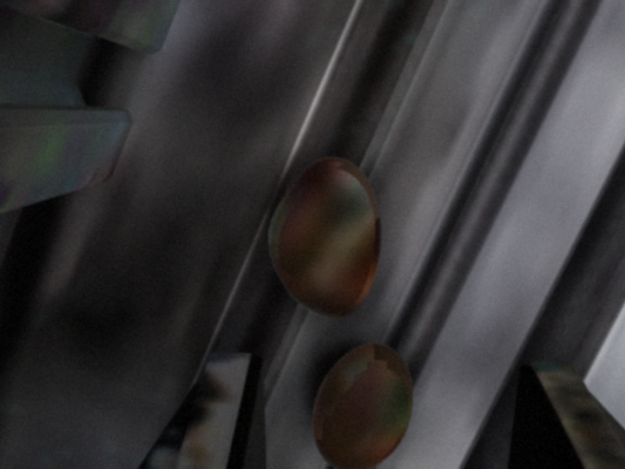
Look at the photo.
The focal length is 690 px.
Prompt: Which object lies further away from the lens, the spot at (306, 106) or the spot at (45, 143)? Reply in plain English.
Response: The spot at (306, 106) is further away.

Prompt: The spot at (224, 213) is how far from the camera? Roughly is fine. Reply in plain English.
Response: Its depth is about 4 in.

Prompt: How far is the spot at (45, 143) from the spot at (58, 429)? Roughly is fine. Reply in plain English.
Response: Straight line: 2 in.

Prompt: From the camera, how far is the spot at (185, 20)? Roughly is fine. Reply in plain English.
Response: That's 4 in.

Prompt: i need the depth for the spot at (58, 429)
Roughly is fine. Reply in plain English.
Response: Approximately 4 in.

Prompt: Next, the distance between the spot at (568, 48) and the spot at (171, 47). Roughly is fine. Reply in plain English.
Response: My estimate is 2 in.

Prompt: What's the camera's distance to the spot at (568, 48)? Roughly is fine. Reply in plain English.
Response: That's 4 in.

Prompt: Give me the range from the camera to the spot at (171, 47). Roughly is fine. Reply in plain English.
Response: 4 in, roughly.

